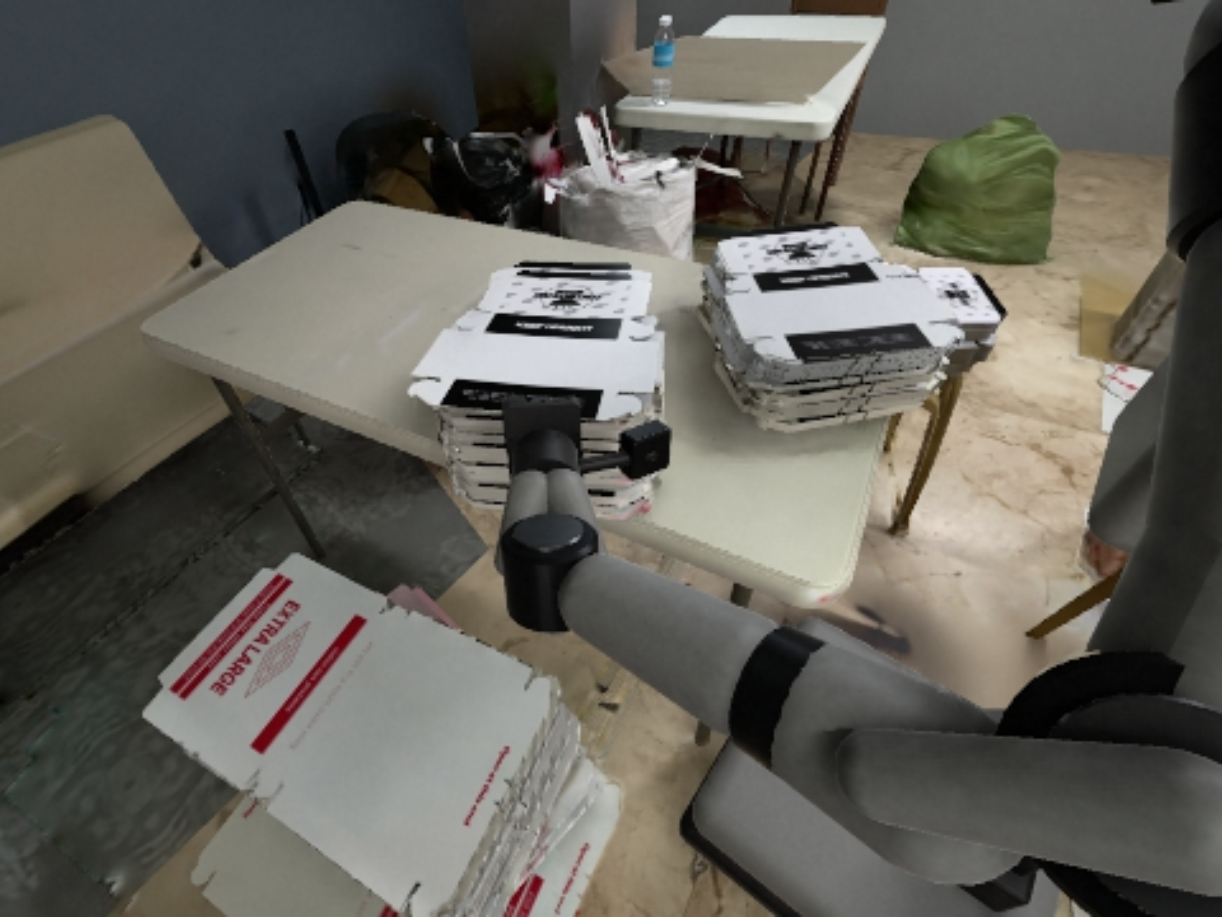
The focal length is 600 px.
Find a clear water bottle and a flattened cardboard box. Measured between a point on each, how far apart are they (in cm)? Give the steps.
Clear water bottle: pixel (665, 31), depth: about 159.5 cm
Flattened cardboard box: pixel (556, 312), depth: about 74.9 cm
Offset in the image plane: about 101.1 cm
Depth offset = 159.5 - 74.9 = 84.6 cm
Total distance = sqrt(offset in the image plane^2 + depth offset^2) = sqrt(101.1^2 + 84.6^2) = 131.8 cm
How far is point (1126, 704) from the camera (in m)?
0.183
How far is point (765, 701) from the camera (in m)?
0.258
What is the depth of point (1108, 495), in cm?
43.6
